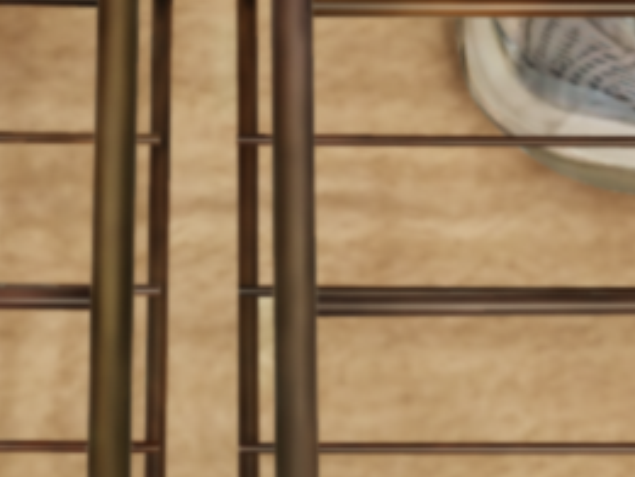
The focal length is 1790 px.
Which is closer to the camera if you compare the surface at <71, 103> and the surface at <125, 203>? The surface at <125, 203>
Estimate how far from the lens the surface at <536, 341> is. 48.7cm
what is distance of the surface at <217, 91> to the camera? 49.4cm
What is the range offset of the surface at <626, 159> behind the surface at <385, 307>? 31.1cm
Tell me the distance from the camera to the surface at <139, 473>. 47.2cm
